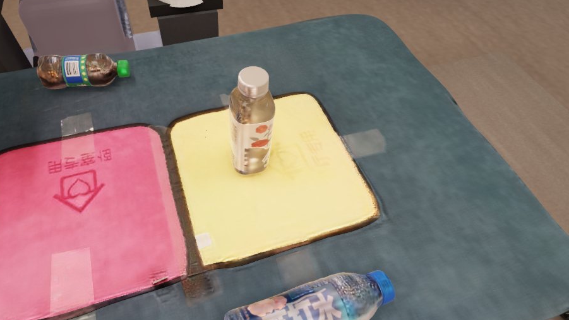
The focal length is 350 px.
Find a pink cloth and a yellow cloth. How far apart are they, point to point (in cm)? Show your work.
Pink cloth: pixel (77, 232), depth ≈ 50.9 cm
Yellow cloth: pixel (324, 204), depth ≈ 54.5 cm
Difference across the image ≈ 36.4 cm
Depth difference = 54.5 - 50.9 = 3.6 cm
Straight-line distance = √(difference across the image² + depth difference²) = √(36.4² + 3.6²) = 36.6 cm
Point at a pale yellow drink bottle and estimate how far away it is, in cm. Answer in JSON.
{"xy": [244, 141], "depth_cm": 49.4}
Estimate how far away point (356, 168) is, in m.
0.59
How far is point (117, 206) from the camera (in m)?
0.54
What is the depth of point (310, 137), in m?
0.62
